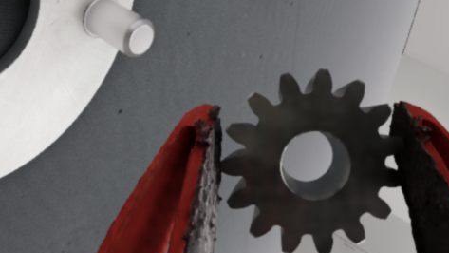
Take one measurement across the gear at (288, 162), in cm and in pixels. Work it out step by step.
Physical size ≈ 3.7 cm
Edge pixels: (219, 162), (385, 162)
Size in pixels = 385 - 219 = 166 px
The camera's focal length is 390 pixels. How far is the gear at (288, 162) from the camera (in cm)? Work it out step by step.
Depth = focal length · physical size / size in pixels = 390 · 3.7 / 166 = 8.7 cm
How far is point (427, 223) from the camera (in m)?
0.070
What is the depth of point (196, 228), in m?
0.061
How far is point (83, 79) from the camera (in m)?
0.145
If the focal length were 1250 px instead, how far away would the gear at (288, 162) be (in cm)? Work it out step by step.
Depth = focal length · physical size / size in pixels = 1250 · 3.7 / 166 = 27.9 cm
